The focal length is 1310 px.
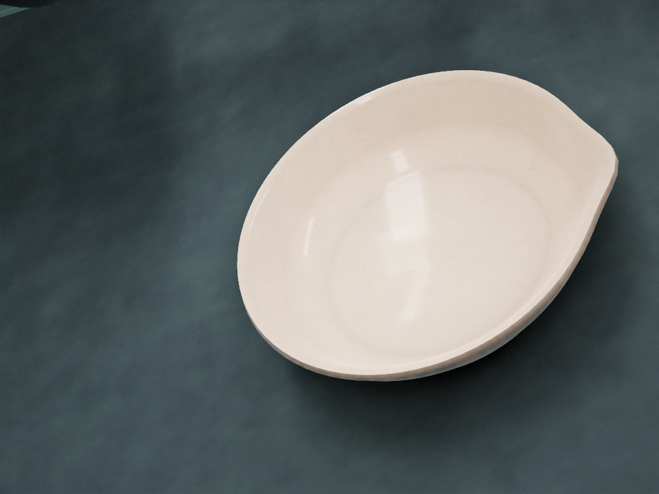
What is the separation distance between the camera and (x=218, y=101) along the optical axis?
1.216 ft

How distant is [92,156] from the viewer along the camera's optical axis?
37.8cm

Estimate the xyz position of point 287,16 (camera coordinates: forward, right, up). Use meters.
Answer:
(0.382, -0.012, 0.067)

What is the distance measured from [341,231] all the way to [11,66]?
164 mm

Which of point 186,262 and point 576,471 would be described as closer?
point 576,471

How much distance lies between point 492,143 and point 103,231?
0.11m

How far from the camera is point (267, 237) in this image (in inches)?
11.88

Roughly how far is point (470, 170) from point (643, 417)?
7.6cm

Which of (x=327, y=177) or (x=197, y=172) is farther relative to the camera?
(x=197, y=172)

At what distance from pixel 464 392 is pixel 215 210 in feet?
0.32

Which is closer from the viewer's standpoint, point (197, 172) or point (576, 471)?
point (576, 471)

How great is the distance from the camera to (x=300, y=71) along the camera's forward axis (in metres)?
0.36

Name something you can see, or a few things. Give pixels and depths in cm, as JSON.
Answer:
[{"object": "small white dish", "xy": [449, 182], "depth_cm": 30.8}]

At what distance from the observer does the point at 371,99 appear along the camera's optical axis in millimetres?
310

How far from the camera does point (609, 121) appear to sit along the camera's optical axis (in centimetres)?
30.8

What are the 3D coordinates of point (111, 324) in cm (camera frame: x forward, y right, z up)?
(33.4, -5.6, -2.0)

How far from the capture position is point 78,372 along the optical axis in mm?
328

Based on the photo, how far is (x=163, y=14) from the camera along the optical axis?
40.7cm
